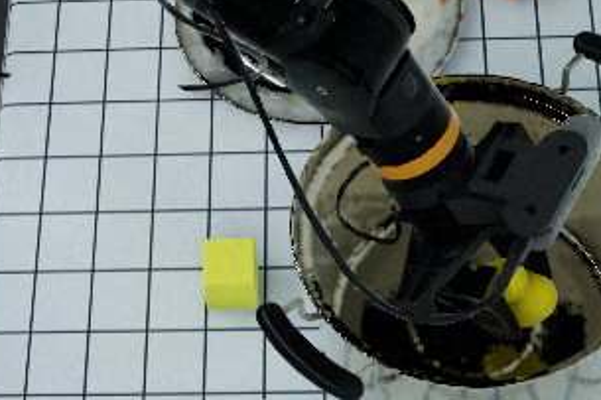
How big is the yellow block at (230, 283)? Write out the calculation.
Physical span ≈ 4.7 cm
Edges: (230, 238), (230, 308)
Apparent span = 308 − 238 = 70 px
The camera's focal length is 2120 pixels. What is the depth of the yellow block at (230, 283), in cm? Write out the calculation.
Depth = focal length × physical span ÷ apparent span = 2120 × 4.7 ÷ 70 = 142.3 cm
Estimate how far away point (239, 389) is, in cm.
136.5
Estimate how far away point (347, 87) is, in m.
1.172
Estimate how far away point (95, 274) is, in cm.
143.0
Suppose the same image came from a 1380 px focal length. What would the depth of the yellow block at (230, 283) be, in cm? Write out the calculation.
Depth = focal length × physical span ÷ apparent span = 1380 × 4.7 ÷ 70 = 92.7 cm
